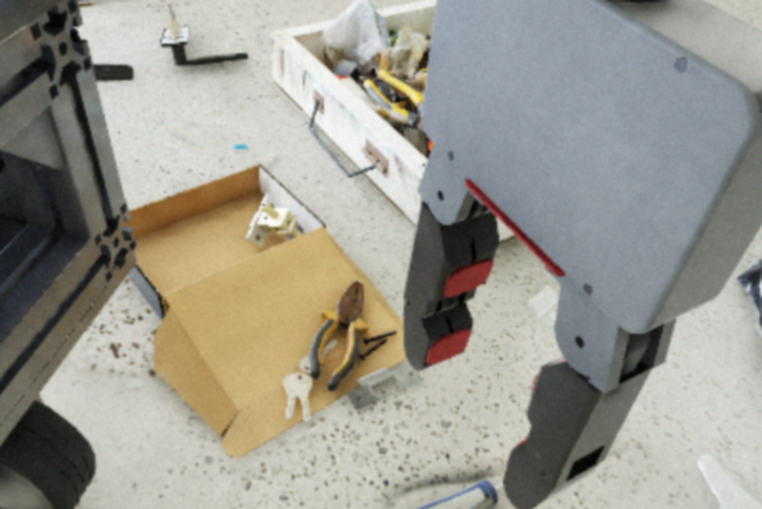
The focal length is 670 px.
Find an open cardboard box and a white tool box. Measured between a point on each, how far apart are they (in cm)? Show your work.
Open cardboard box: pixel (225, 357), depth ≈ 65.6 cm
White tool box: pixel (320, 96), depth ≈ 93.0 cm
Gap in the image plane ≈ 33.8 cm
Depth gap = 93.0 - 65.6 = 27.4 cm
Total distance = √(gap in the image plane² + depth gap²) = √(33.8² + 27.4²) = 43.5 cm
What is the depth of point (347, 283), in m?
0.74
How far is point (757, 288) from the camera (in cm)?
79.9
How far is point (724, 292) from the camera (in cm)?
82.1
